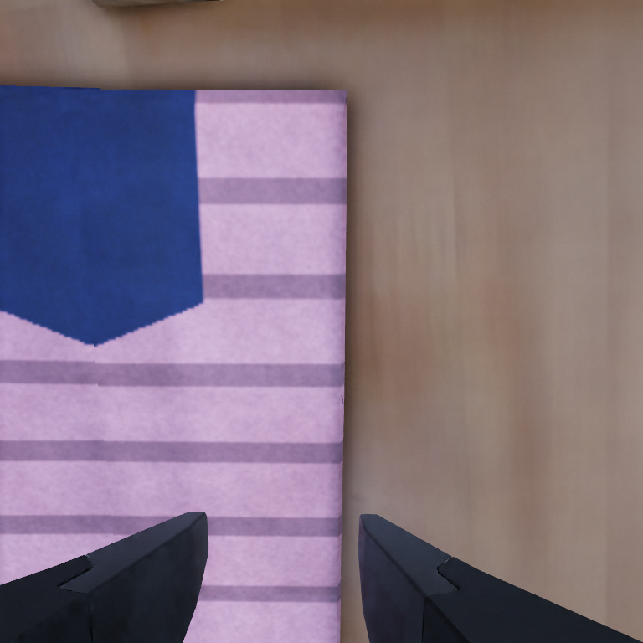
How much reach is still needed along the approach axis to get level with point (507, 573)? 2.0 inches.
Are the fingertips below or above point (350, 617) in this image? Above.
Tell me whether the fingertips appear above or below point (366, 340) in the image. Below.
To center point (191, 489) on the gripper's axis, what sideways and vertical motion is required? Left 1.3 inches, then down 0.6 inches.
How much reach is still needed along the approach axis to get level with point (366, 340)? 2.0 inches.
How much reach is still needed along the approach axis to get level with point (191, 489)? 1.7 inches.
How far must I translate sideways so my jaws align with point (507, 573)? Right 2.8 inches.
